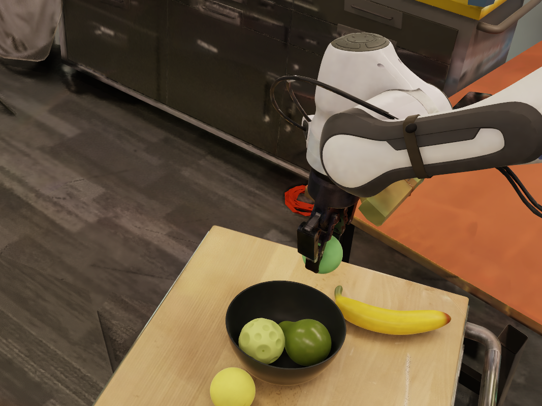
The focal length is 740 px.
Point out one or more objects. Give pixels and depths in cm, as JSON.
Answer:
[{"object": "green toy pear", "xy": [302, 334], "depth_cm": 102.2}, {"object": "yellow ball", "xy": [227, 384], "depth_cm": 95.2}, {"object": "yellow toy banana", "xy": [420, 324], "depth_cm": 110.1}]

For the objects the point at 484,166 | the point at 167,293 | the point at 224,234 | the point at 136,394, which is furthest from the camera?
the point at 224,234

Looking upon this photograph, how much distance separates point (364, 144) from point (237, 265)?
0.497 m

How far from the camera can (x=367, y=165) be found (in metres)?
0.784

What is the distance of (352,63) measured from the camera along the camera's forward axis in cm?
85.6

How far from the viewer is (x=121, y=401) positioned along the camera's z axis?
984 millimetres

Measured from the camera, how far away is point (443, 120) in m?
0.720

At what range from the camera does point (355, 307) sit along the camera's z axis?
1115mm

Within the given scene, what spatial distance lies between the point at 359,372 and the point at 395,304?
0.528 feet

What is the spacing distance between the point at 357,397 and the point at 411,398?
77 millimetres

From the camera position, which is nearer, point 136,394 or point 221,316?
point 136,394

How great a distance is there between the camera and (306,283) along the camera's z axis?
1200 millimetres

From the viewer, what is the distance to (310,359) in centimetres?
102.0

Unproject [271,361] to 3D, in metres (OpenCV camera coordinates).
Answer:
(0.001, 0.221, 1.030)

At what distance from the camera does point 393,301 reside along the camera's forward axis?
118.4 cm

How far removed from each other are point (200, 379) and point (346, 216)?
0.307 meters

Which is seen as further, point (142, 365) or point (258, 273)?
point (258, 273)

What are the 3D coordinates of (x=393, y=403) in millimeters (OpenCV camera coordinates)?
(169, 277, 1020)
